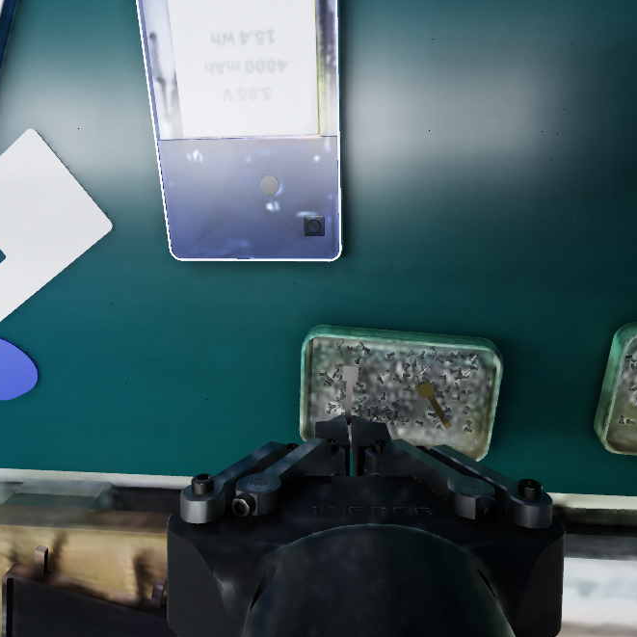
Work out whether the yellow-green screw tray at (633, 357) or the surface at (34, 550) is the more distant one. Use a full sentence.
Measured from the camera, the farther of the yellow-green screw tray at (633, 357) and the surface at (34, 550) is the surface at (34, 550).

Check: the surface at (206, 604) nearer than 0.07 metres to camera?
No.

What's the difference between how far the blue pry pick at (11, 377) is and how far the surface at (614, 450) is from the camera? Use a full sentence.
From the camera, the blue pry pick at (11, 377) is more distant than the surface at (614, 450) by 0.044 metres.

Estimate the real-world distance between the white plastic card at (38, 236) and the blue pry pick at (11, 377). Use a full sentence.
The real-world distance between the white plastic card at (38, 236) and the blue pry pick at (11, 377) is approximately 0.083 metres.

